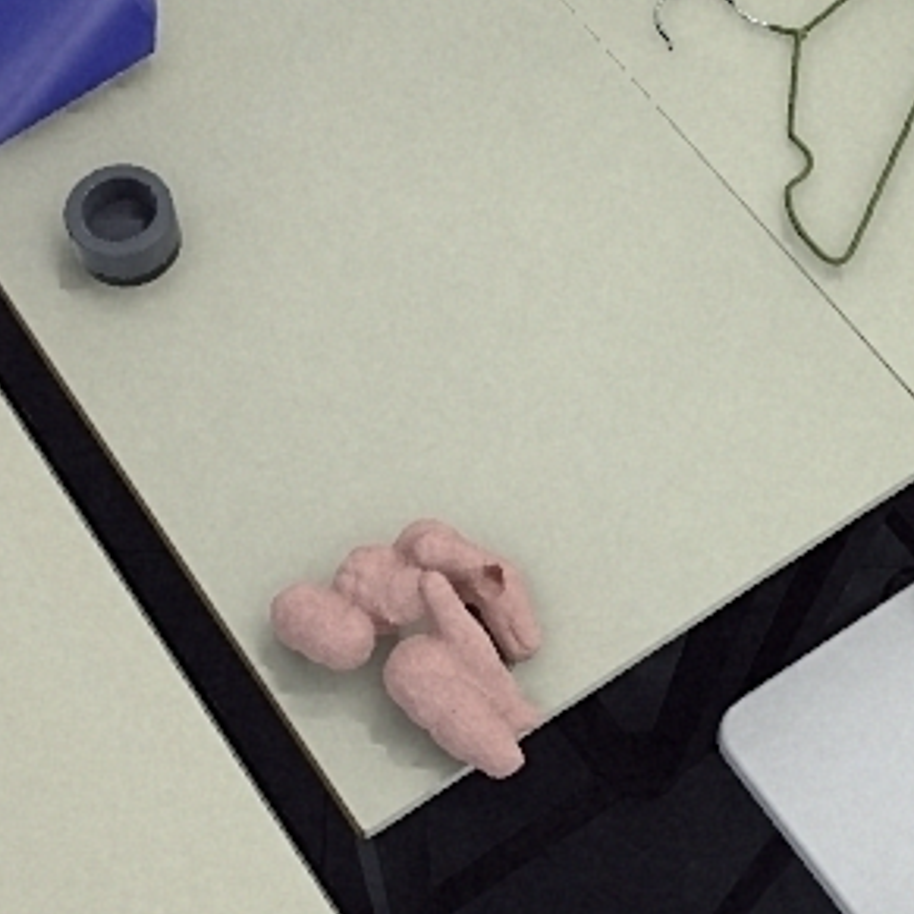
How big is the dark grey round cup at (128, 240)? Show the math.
Actual size ≈ 7.2 cm
Opposite edges: (104, 166), (143, 285)
Size in the image = sqrt((143 - 104)^2 + (285 - 166)^2) = 125 px
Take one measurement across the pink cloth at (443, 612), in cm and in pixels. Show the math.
Actual size ≈ 9.0 cm
Opposite edges: (389, 693), (485, 550)
Size in the image = sqrt((485 - 389)^2 + (693 - 550)^2) = 172 px
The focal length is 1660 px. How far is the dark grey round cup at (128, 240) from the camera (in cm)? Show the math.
Depth = focal length * actual size / size in the image = 1660 * 7.2 / 125 = 95.6 cm
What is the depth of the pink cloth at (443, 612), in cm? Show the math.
Depth = focal length * actual size / size in the image = 1660 * 9.0 / 172 = 86.9 cm
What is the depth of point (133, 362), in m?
0.966
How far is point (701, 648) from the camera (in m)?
1.306
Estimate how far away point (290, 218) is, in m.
1.000
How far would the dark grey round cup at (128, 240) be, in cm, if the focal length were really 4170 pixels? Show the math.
Depth = focal length * actual size / size in the image = 4170 * 7.2 / 125 = 240.2 cm
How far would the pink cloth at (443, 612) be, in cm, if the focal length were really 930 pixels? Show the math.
Depth = focal length * actual size / size in the image = 930 * 9.0 / 172 = 48.7 cm
